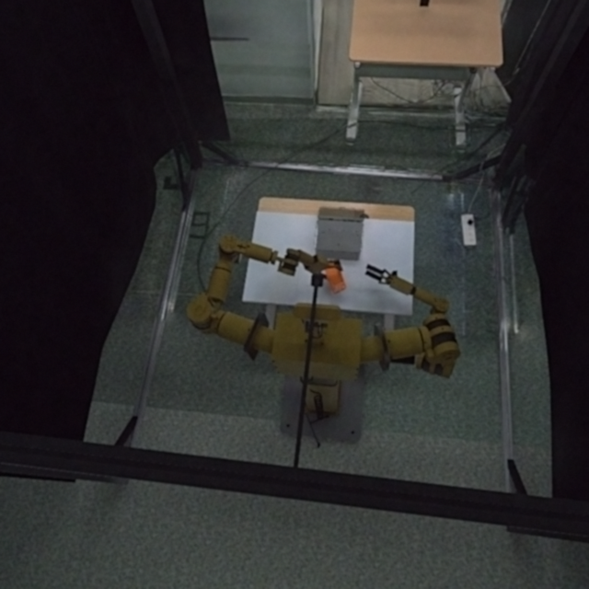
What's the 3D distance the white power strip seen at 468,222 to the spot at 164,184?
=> Roughly 203 cm
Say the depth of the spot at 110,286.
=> Roughly 286 cm
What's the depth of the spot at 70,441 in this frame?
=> Roughly 78 cm
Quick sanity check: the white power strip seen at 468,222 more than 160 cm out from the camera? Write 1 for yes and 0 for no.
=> 1
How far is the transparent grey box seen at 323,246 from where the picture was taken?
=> Roughly 255 cm
